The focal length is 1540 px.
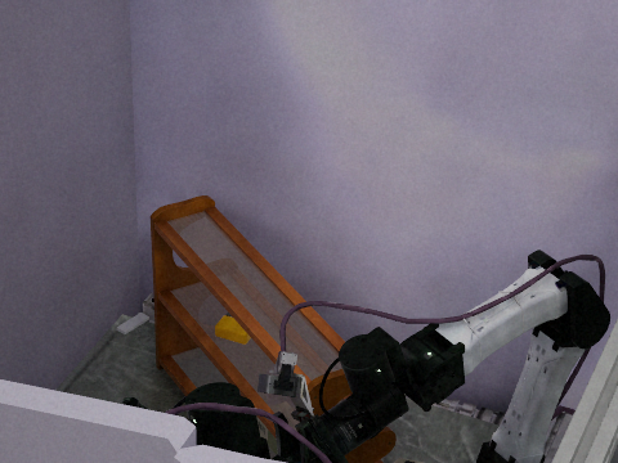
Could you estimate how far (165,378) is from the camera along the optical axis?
2507 mm

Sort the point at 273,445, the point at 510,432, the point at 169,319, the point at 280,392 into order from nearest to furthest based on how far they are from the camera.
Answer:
the point at 280,392
the point at 510,432
the point at 273,445
the point at 169,319

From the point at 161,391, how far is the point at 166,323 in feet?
0.361

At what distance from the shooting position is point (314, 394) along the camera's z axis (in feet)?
6.667

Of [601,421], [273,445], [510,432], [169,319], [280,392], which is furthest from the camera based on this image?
[169,319]

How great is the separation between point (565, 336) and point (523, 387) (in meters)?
0.110

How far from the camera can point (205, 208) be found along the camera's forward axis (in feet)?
7.871

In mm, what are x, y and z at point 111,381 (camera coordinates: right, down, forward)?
(-320, 243, 2498)

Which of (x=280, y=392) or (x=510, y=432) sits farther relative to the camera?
(x=510, y=432)

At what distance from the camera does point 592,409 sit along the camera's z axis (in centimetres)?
101.9

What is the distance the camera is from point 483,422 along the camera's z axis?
8.006ft

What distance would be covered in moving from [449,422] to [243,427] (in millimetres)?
938

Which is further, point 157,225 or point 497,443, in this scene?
point 157,225

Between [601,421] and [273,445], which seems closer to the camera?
[601,421]

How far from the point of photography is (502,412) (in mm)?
2516

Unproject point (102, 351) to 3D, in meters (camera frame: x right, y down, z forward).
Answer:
(-0.343, 0.200, 2.561)

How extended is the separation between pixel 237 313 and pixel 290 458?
31.3 cm

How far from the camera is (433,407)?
8.097 feet

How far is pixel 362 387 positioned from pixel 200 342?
1.766ft

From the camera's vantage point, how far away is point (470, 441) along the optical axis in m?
2.401

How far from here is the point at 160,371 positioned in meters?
2.523

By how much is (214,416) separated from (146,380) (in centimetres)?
97.1

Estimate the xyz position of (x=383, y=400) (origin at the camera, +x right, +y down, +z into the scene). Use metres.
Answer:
(0.091, 0.207, 1.882)
